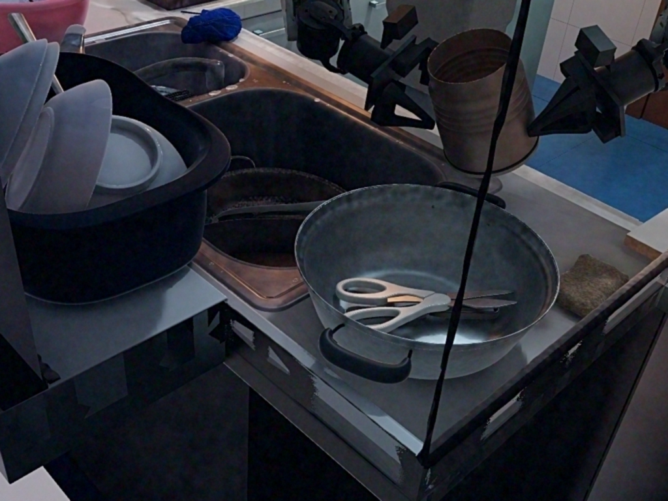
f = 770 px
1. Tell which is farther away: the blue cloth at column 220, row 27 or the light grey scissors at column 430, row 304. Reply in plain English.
I'd go with the blue cloth.
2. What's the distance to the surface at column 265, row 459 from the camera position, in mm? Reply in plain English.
Depth: 876 mm.
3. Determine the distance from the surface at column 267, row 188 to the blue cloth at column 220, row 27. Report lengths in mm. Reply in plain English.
It's about 351 mm.
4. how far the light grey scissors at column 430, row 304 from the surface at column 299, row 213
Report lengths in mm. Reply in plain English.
The distance is about 445 mm.
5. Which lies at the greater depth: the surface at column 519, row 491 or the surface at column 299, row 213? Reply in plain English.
The surface at column 299, row 213 is deeper.
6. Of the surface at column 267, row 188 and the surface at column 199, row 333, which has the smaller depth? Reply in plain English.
the surface at column 199, row 333
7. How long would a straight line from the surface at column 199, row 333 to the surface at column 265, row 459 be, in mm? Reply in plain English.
approx 201 mm
